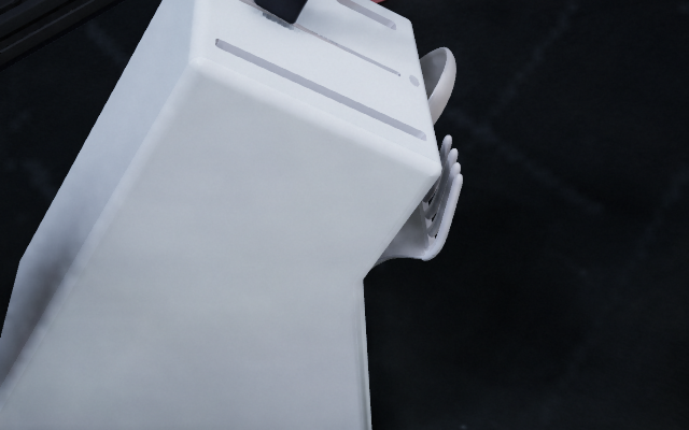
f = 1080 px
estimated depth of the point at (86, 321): 276mm
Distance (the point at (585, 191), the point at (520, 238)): 35mm
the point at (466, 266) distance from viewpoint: 373mm
